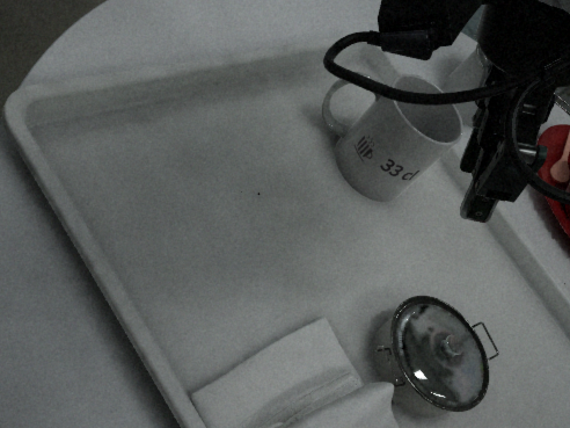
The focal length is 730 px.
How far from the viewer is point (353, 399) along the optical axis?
20.58 inches

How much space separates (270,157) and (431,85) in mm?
168

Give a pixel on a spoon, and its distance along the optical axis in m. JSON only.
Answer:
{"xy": [556, 169], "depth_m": 0.878}

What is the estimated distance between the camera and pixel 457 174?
782 millimetres

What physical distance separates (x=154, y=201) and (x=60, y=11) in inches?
49.36

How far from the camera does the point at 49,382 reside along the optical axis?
18.28 inches

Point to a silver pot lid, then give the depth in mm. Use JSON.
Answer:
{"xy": [426, 328], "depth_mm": 584}

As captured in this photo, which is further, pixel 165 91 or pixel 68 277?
pixel 165 91

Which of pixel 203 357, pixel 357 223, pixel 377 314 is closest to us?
pixel 203 357

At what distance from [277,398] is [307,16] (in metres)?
0.462

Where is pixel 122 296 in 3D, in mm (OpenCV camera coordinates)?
(-107, 54, 485)

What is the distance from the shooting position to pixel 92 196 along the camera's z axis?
0.550m

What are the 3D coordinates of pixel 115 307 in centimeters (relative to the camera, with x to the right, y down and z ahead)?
(-11.1, 6.1, 48.1)

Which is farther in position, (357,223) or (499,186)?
(357,223)

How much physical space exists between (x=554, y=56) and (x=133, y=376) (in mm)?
331

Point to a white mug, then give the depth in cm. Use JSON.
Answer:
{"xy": [389, 164], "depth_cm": 66.3}

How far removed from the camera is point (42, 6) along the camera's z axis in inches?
65.07

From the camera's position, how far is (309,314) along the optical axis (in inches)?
23.19

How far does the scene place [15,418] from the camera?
1.454 ft

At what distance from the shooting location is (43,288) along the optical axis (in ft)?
1.626
